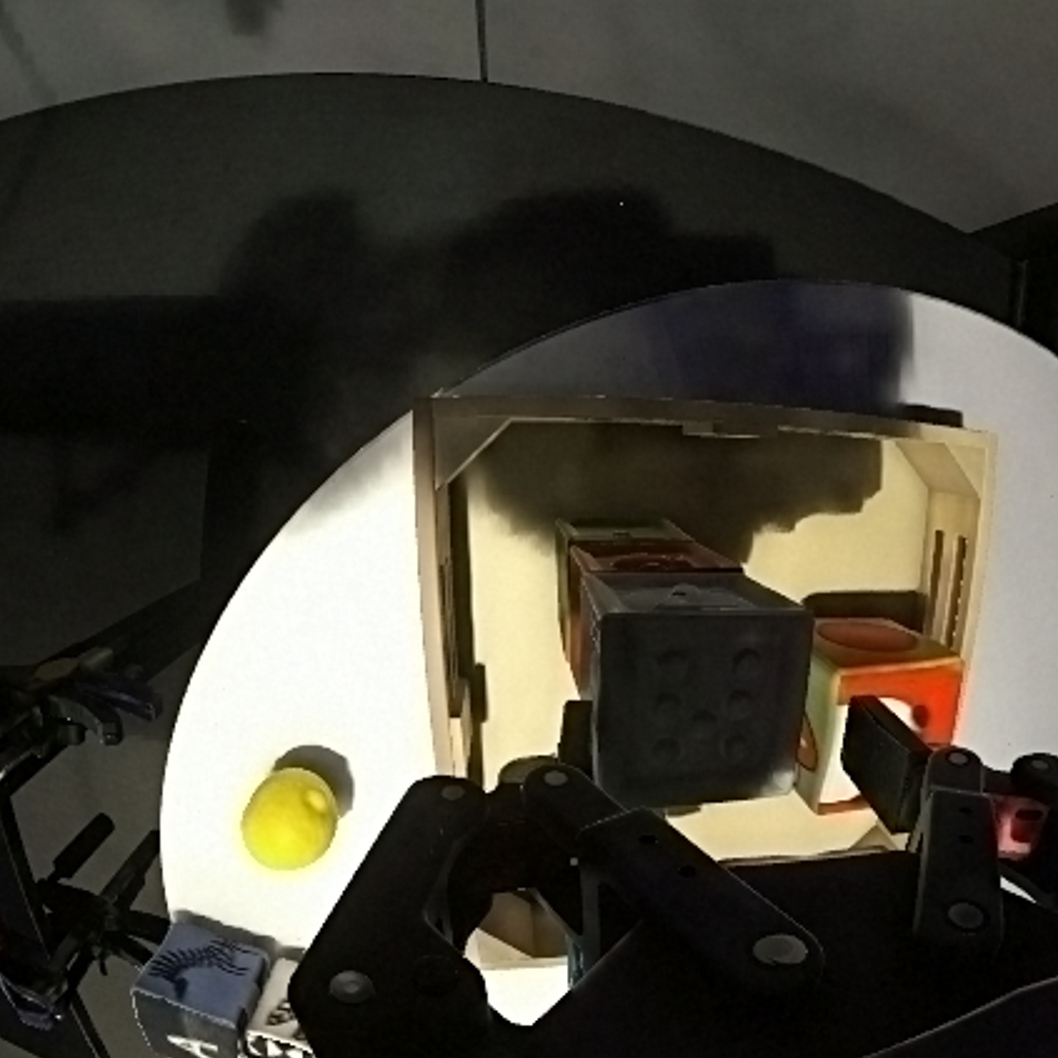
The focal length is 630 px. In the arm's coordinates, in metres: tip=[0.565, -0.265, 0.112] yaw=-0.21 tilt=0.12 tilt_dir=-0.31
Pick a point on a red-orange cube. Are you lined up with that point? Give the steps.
Red-orange cube: at (691, 554)
Going straight down, the gripper lands at: (677, 662)
Error right in the picture ~ 0.014 m
Error up in the picture ~ 0.030 m
Picture right, in the arm's axes = (cos(yaw), sin(yaw)) = (cos(-0.21), sin(-0.21)) = (0.978, -0.208)
Picture up, in the arm's axes = (-sin(yaw), cos(yaw)) = (0.208, 0.978)
Move = error right * picture right + error up * picture up = 0.014 * (0.978, -0.208) + 0.030 * (0.208, 0.978) = (0.020, 0.026) m
Target = tip + move = (0.565, -0.265) + (0.020, 0.026) = (0.585, -0.239) m
Length of the move = sqrt(0.020**2 + 0.026**2) = 0.033 m
Lined up (within 0.02 m)? 0.033 >= 0.02, so no
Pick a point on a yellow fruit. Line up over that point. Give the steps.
Yellow fruit: at (273, 836)
Going straight down, the gripper lands at: (677, 662)
Error right in the picture ~ -0.184 m
Error up in the picture ~ -0.113 m
Picture right, in the arm's axes = (cos(yaw), sin(yaw)) = (cos(-0.21), sin(-0.21)) = (0.978, -0.208)
Picture up, in the arm's axes = (-sin(yaw), cos(yaw)) = (0.208, 0.978)
Move = error right * picture right + error up * picture up = -0.184 * (0.978, -0.208) + (-0.113) * (0.208, 0.978) = (-0.203, -0.072) m
Target = tip + move = (0.565, -0.265) + (-0.203, -0.072) = (0.362, -0.337) m
Length of the move = sqrt((-0.203)**2 + (-0.072)**2) = 0.215 m
Already lined up (within 0.02 m)? 0.215 >= 0.02, so no
